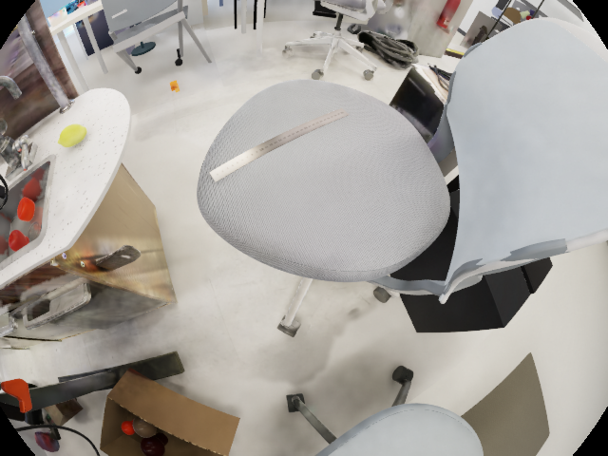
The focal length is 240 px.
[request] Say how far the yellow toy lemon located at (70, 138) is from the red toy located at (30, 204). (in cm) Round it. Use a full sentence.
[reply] The direct distance between the yellow toy lemon located at (70, 138) and the red toy located at (30, 204) works out to 18 centimetres.
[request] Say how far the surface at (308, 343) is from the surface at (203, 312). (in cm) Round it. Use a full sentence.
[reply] From the surface at (308, 343) to the surface at (203, 312) it is 36 centimetres.
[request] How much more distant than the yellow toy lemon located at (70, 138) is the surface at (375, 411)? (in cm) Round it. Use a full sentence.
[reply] The camera's distance to the surface at (375, 411) is greater than its distance to the yellow toy lemon located at (70, 138) by 41 centimetres.
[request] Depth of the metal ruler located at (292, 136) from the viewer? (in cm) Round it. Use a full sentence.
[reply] As far as I can tell, the metal ruler located at (292, 136) is 43 centimetres from the camera.
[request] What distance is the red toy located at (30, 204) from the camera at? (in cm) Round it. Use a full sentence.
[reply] In this image, the depth of the red toy located at (30, 204) is roughly 25 centimetres.
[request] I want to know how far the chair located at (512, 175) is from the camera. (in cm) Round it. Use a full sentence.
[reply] The scene depth at the chair located at (512, 175) is 22 centimetres.
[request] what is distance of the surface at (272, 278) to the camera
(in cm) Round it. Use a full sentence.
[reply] The estimated depth of the surface at (272, 278) from the camera is 79 centimetres.
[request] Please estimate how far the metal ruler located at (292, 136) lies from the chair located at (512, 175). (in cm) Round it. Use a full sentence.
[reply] The actual distance between the metal ruler located at (292, 136) and the chair located at (512, 175) is close to 37 centimetres.
